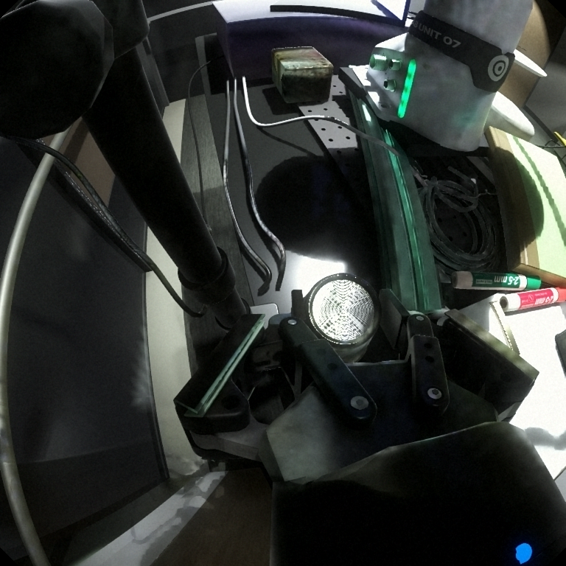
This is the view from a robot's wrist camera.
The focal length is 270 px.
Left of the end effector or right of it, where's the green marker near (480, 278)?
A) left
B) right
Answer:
B) right
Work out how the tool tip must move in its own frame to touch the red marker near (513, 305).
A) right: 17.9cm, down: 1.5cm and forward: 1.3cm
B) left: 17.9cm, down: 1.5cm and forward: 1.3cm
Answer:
A) right: 17.9cm, down: 1.5cm and forward: 1.3cm
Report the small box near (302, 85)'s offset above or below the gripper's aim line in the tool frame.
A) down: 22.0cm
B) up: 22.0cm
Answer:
B) up: 22.0cm
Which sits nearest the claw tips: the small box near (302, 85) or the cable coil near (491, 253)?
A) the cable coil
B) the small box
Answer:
A) the cable coil
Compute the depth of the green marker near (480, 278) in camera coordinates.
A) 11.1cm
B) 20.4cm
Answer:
B) 20.4cm
